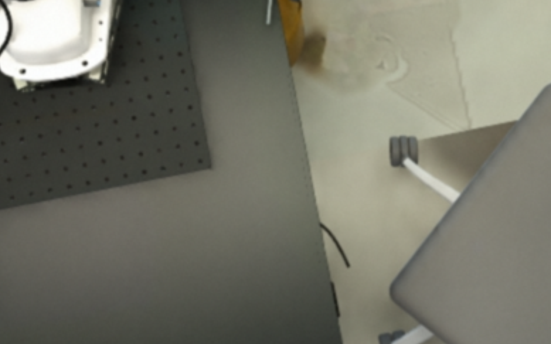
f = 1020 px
[request] Estimate the real-world distance between the spot at pixel (x=312, y=211) and the spot at pixel (x=490, y=307).
[reply] ~1.3 ft
[request] Is the spot at pixel (x=327, y=187) less than 5 ft out from the lens? Write 1 for yes and 0 for no.
[reply] 0
[request] Give the range difference of the spot at pixel (x=547, y=146) relative to the spot at pixel (x=235, y=111).
[reply] ~0.8 ft
[request] If you stretched a string from the spot at pixel (x=547, y=146) straight to the spot at pixel (x=10, y=279), how long would it be?
[reply] ~2.8 ft
[request] In terms of depth, which comes first from the camera: the spot at pixel (x=312, y=211) or the spot at pixel (x=526, y=143)?
[reply] the spot at pixel (x=312, y=211)
[request] Which is closer: the spot at pixel (x=490, y=307), the spot at pixel (x=10, y=279)?
[reply] the spot at pixel (x=10, y=279)
[request] Tell me the distance between the spot at pixel (x=235, y=111) and the spot at pixel (x=526, y=143).
[reply] ~1.7 ft
